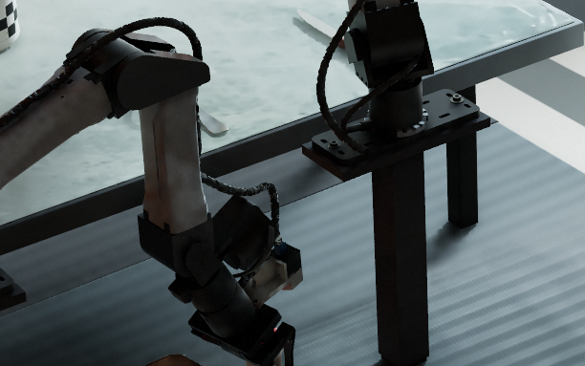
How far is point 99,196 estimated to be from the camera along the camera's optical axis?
3025 millimetres

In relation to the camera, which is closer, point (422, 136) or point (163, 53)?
point (163, 53)

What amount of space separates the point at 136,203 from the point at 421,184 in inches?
13.34

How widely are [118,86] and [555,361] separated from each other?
0.732 m

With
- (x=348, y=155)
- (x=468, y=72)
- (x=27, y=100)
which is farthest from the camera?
(x=468, y=72)

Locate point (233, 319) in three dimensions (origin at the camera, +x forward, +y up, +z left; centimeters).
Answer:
(309.6, -15.8, 6.8)

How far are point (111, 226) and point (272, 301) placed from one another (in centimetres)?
30.0

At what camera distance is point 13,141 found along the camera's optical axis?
2790mm

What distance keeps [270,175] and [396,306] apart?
0.529 m

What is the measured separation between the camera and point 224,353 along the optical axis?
10.796 feet

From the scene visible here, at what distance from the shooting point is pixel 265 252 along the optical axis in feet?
10.072

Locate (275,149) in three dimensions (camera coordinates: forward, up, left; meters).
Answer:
(3.142, 0.039, 0.020)

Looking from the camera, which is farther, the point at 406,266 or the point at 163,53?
the point at 406,266

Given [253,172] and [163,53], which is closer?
[163,53]

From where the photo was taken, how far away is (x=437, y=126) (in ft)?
10.142

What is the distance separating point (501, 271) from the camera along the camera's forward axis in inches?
134.91

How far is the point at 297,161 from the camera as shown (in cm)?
370.1

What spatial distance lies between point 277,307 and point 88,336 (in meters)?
0.243

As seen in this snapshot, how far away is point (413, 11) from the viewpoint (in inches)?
119.73

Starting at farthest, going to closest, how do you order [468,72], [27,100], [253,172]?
1. [253,172]
2. [468,72]
3. [27,100]

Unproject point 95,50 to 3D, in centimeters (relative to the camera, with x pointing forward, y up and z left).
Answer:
(282.8, 14.1, 21.0)

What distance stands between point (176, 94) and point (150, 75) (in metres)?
0.047

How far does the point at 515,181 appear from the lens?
11.890 feet
